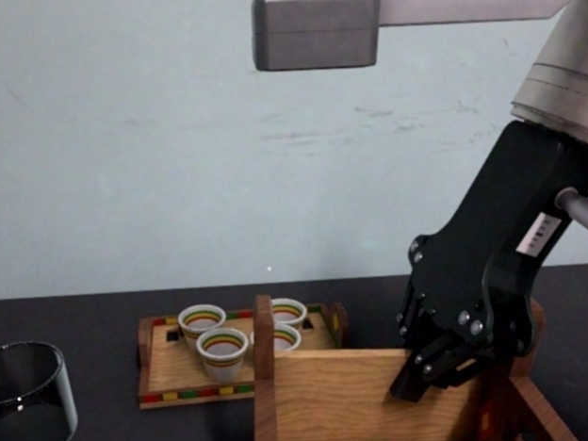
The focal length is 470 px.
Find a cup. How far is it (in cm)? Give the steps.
Position in the image: (224, 349)
Edges: (211, 376), (227, 328)
Apparent size = sqrt((227 - 211)^2 + (376 - 328)^2) = 51 px
True size: about 4.1 cm
Depth = focal length * true size / apparent size = 470 * 4.1 / 51 = 37.8 cm
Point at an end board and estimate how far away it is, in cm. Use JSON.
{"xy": [266, 409], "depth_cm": 21.6}
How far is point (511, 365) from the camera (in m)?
0.232
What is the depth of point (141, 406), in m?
0.353
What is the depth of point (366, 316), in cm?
46.9
